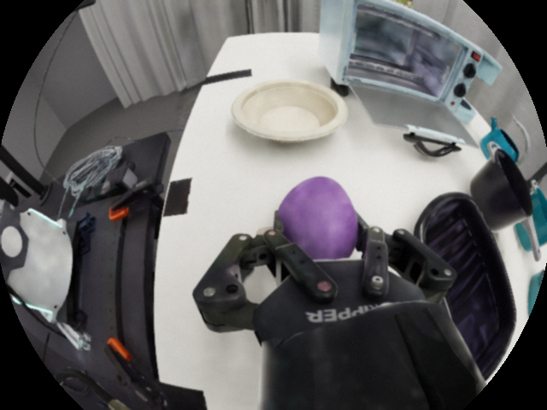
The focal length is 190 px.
* **camera proximity the light blue oven @ column 397, row 66 vs the black saucepan @ column 491, row 185:** black saucepan
* **estimated 3D distance, the black saucepan @ column 491, row 185 to the surface at column 311, row 154 (millimetres):** 273
* **Euclidean distance the light blue oven @ column 397, row 66 to the beige bowl @ column 293, row 108 (millimetres):** 371
* **the beige bowl @ column 293, row 108 camera depth (millimetres):** 281
* **the surface at column 275, row 316 distance from the surface at column 197, row 343 (millimetres):** 130
* **the surface at column 120, row 185 depth estimate (millimetres):** 240
